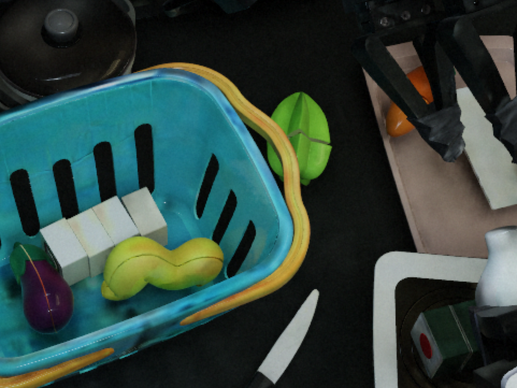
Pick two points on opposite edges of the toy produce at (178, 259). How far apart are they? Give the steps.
Actual size: about 8.9 cm
Opposite edges: (103, 272), (222, 252)
Size in the image = sqrt((222 - 103)^2 + (272 - 252)^2) = 121 px
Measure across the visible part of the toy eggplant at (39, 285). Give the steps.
Actual size: about 3.3 cm
Opposite edges: (21, 291), (64, 279)
Size in the image = sqrt((64 - 21)^2 + (291 - 279)^2) = 45 px
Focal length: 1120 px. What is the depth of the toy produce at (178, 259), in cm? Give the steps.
Distance = focal length * actual size / size in the image = 1120 * 8.9 / 121 = 82.4 cm
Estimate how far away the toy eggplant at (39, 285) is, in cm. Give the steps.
Distance = focal length * actual size / size in the image = 1120 * 3.3 / 45 = 82.1 cm
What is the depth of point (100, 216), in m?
0.841
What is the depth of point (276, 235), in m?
0.738
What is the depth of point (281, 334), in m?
0.831
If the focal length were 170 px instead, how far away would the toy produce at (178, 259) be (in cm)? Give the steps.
Distance = focal length * actual size / size in the image = 170 * 8.9 / 121 = 12.5 cm
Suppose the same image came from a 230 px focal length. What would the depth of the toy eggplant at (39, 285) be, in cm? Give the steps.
Distance = focal length * actual size / size in the image = 230 * 3.3 / 45 = 16.9 cm
